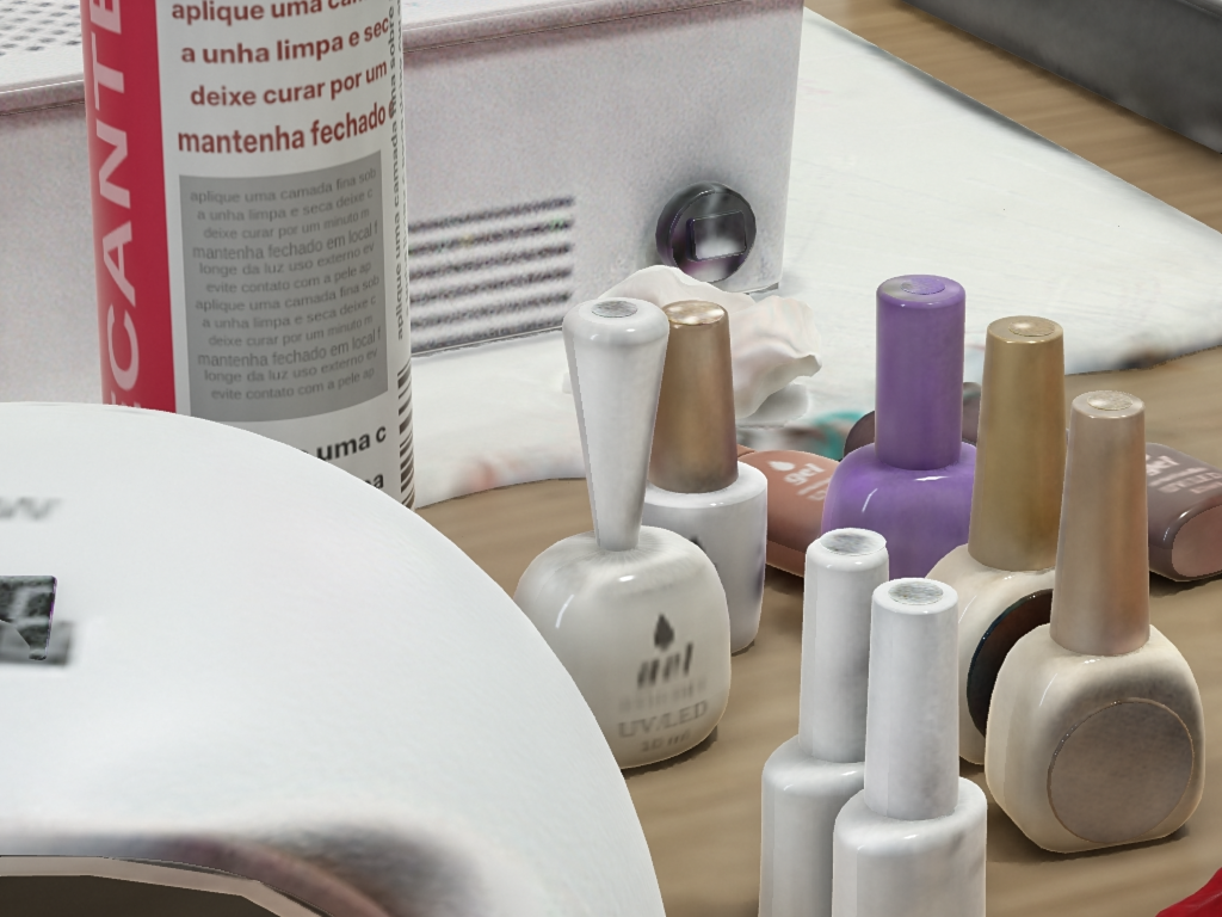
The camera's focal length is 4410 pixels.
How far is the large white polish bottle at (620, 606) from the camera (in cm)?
80.7
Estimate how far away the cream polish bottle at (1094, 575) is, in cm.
79.1
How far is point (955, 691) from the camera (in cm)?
70.6
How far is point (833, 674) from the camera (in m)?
0.72
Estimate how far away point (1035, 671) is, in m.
0.76
